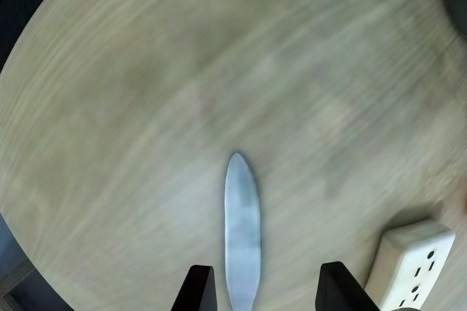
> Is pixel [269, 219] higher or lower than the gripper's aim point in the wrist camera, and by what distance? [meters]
up 0.010 m
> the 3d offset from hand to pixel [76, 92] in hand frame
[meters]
left 0.104 m, up 0.076 m, forward 0.033 m
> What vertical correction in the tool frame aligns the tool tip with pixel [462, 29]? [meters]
up 0.122 m
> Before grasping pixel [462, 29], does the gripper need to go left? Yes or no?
no
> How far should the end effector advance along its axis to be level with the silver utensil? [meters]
0.046 m
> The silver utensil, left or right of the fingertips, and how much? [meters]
left 0.010 m
